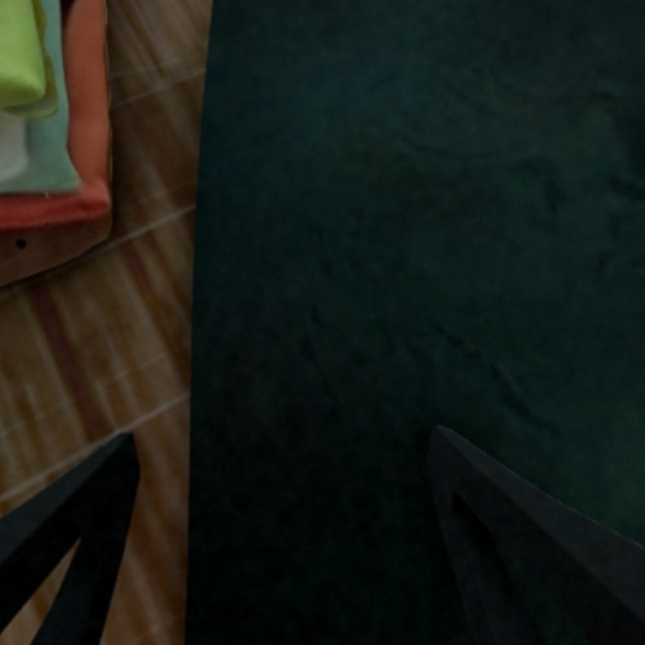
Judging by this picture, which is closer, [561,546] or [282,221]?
[561,546]

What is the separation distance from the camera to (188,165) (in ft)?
0.462

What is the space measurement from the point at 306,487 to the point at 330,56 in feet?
0.455

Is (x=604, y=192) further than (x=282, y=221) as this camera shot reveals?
Yes

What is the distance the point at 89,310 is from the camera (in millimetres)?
126

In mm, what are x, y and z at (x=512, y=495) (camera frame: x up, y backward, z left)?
(-28, -78, -31)

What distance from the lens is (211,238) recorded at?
0.127 m

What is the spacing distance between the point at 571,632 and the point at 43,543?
131mm

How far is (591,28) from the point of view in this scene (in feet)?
0.537

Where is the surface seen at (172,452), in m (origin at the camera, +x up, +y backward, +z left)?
(-0.037, -0.122, 0.044)

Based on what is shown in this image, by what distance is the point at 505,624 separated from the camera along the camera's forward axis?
8.8 cm

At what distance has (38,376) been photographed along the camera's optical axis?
0.121 metres

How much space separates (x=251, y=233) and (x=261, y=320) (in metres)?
0.027

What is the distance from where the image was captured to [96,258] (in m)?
0.130

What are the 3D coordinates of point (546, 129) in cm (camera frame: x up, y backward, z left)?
(6.7, -14.8, -7.5)

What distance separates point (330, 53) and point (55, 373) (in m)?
0.139

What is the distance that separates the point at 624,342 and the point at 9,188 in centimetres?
19.0

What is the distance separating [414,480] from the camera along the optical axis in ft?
0.402

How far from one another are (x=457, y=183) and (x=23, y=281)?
14.4 cm

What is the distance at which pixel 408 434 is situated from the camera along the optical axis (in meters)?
0.125

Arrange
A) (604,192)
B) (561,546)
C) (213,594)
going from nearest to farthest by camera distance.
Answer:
(561,546) → (213,594) → (604,192)

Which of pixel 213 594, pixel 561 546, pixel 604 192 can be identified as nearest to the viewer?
pixel 561 546

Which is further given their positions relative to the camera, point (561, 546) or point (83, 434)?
point (83, 434)
